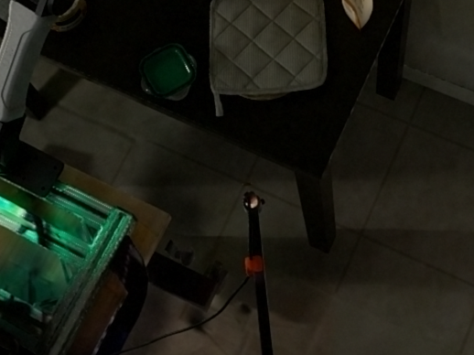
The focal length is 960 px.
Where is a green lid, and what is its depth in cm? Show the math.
Pixel: (167, 67)
Endpoints: (145, 83), (190, 58)
Apparent size = √((190 − 145)² + (83 − 58)²) = 51 px
True size ≈ 9.0 cm
Distance = focal length × true size / apparent size = 960 × 9.0 / 51 = 169.4 cm
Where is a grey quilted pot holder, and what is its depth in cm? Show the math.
Pixel: (250, 59)
Endpoints: (209, 53), (326, 45)
Apparent size = √((326 − 209)² + (53 − 45)²) = 117 px
True size ≈ 21.0 cm
Distance = focal length × true size / apparent size = 960 × 21.0 / 117 = 172.3 cm
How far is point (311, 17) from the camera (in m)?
1.74
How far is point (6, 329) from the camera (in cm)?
156.5
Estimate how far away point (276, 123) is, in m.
1.69
